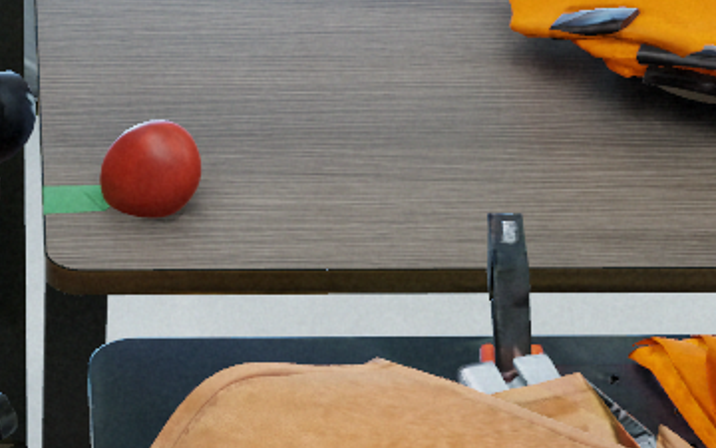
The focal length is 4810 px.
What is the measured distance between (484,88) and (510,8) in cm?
8.3

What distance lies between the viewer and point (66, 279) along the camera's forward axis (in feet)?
7.181

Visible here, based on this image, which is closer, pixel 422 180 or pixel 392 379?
pixel 392 379

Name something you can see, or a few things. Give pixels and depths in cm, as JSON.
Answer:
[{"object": "red tomato", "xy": [160, 168], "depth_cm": 221.0}]

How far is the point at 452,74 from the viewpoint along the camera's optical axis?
2.352m

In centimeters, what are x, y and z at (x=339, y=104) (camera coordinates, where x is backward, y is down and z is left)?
(-232.3, -5.8, 0.9)

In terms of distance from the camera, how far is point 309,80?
2.341 m

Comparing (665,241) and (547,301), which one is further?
(547,301)

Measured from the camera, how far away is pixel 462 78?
2349 mm

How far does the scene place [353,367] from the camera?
193.0 cm

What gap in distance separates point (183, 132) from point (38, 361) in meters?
1.188

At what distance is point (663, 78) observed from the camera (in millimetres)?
2300

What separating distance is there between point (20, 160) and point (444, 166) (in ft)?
1.100

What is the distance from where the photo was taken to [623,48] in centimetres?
230.1

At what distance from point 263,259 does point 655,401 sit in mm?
260

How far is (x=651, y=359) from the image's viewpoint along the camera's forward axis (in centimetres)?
202.2

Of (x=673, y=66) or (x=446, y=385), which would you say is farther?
(x=673, y=66)

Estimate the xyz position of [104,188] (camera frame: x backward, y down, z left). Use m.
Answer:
(-2.229, -0.017, 0.118)
